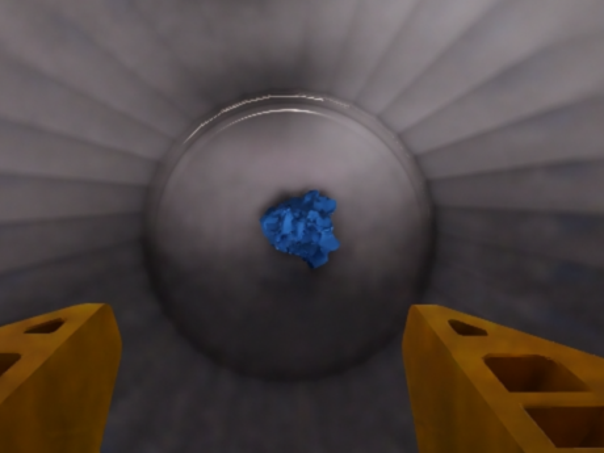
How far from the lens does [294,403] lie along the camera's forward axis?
0.291 metres

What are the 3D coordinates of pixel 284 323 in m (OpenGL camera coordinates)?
(-0.012, -0.066, -0.320)

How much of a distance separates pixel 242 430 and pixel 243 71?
0.638 ft

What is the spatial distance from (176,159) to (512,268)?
210 mm

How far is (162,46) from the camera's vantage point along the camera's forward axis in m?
0.196

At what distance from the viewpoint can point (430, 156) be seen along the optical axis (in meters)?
0.285

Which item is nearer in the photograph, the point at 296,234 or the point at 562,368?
the point at 562,368

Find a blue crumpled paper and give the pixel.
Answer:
[292,223]

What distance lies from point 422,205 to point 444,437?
0.252 m

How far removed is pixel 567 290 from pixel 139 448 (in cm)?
18.7

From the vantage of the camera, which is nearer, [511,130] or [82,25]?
[82,25]

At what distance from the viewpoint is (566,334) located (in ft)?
0.573

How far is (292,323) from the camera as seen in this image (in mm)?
320

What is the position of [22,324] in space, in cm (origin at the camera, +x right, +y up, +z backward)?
(-4.8, -1.7, -8.0)

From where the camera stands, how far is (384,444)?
0.228 m

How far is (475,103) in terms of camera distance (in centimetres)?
19.9

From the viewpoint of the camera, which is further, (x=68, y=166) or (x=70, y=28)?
(x=68, y=166)

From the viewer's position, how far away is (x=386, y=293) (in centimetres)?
32.0
